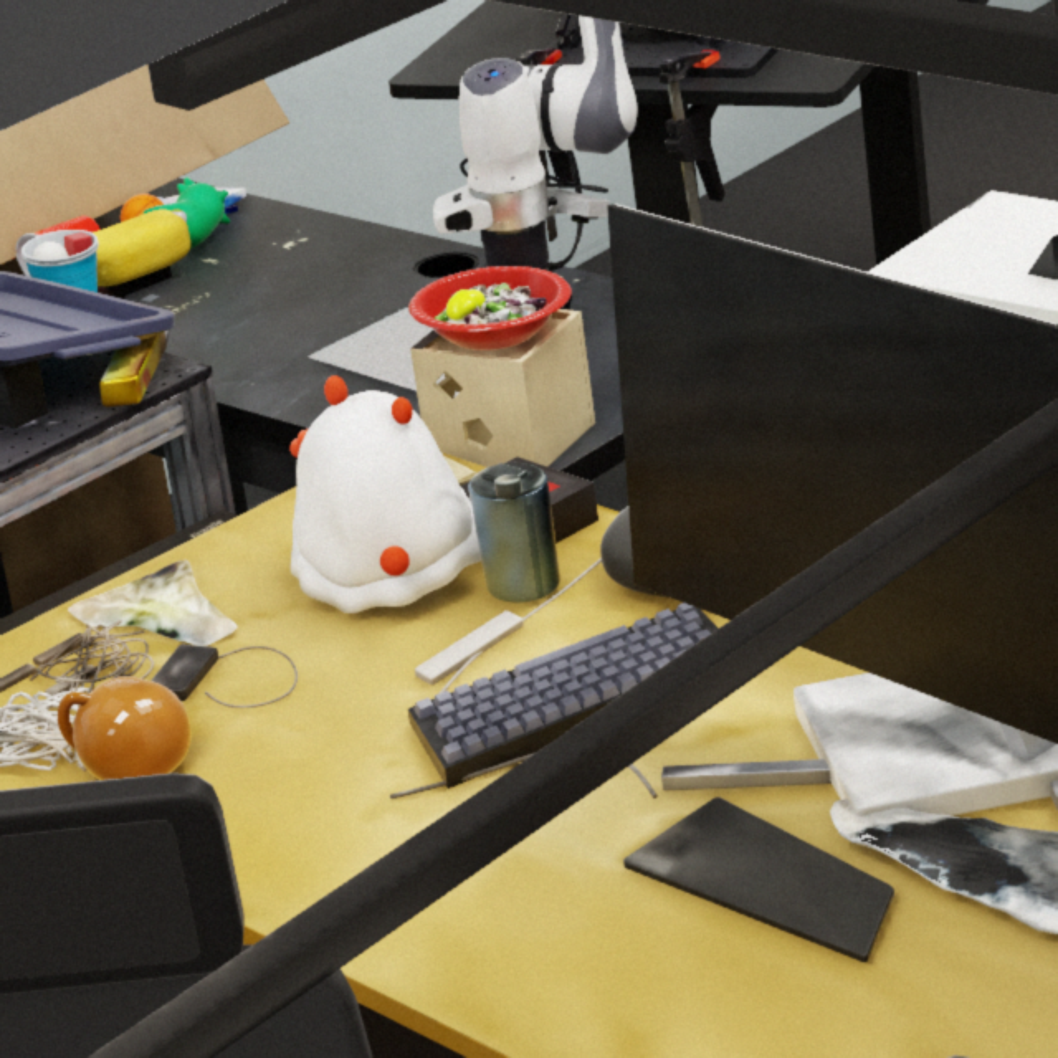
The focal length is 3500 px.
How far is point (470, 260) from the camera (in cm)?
440.0
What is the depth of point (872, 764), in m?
3.086
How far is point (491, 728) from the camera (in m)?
3.223
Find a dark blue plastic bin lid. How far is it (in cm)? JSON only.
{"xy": [68, 329], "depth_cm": 399.1}
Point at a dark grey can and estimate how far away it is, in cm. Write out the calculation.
Position in the image: (524, 577)
Edges: (504, 462), (527, 601)
Size in pixels = √((527 − 504)² + (601 − 462)²) = 141 px
Physical size ≈ 14.0 cm
Distance from the camera = focal length × physical size / size in pixels = 3500 × 14.0 / 141 = 347.5 cm
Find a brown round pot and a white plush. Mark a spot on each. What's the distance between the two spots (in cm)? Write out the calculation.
Brown round pot: at (136, 711), depth ≈ 323.5 cm
White plush: at (364, 505), depth ≈ 344.8 cm
Gap in the image plane ≈ 27.8 cm
Depth gap = 344.8 − 323.5 = 21.3 cm
Distance = √(gap in the image plane² + depth gap²) = √(27.8² + 21.3²) = 35.0 cm
